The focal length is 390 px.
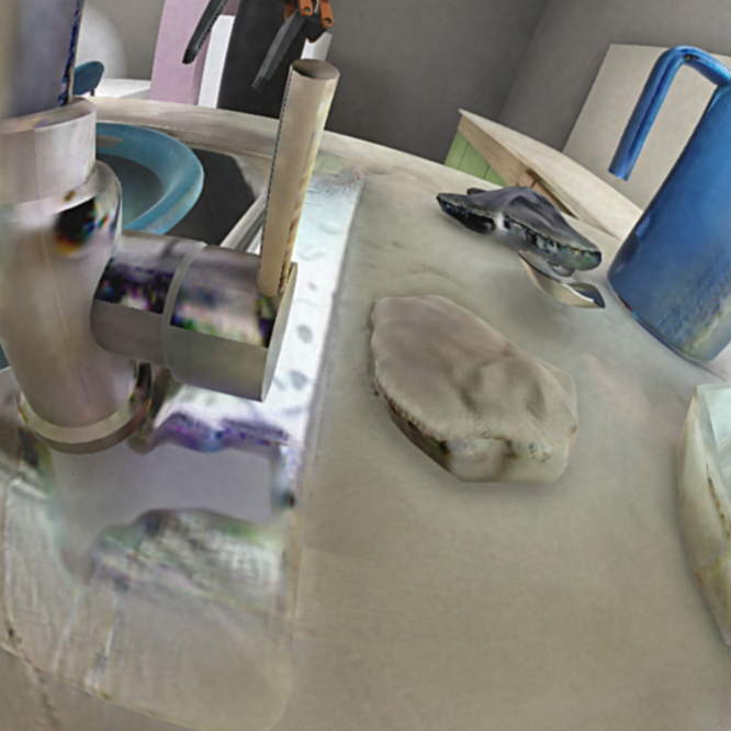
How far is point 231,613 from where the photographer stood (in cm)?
8.0

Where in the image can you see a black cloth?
[491, 211]

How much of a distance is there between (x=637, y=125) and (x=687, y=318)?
166 millimetres

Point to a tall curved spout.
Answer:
[37, 68]

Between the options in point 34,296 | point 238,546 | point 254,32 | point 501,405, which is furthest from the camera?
point 254,32

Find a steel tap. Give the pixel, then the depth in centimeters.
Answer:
(63,222), 6.0 centimeters

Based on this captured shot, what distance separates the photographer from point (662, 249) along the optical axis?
0.820 feet

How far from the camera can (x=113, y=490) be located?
3.77 inches

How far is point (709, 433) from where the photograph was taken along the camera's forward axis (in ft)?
0.415

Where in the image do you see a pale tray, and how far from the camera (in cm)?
[722,583], 9.5 cm

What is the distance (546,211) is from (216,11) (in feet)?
1.001

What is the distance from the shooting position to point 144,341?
8.2 cm

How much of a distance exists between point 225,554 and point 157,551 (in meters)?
0.018

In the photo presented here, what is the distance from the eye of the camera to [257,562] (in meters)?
0.091

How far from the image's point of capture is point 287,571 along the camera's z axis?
0.092 metres

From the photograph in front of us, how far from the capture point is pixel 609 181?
1298 millimetres

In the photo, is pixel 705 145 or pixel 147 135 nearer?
pixel 705 145

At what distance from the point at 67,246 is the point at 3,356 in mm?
175

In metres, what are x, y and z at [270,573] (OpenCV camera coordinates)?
(-0.025, 0.054, 0.090)

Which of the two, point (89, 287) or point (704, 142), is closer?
point (89, 287)

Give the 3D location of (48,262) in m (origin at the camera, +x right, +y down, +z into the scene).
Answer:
(-0.067, -0.019, 0.062)
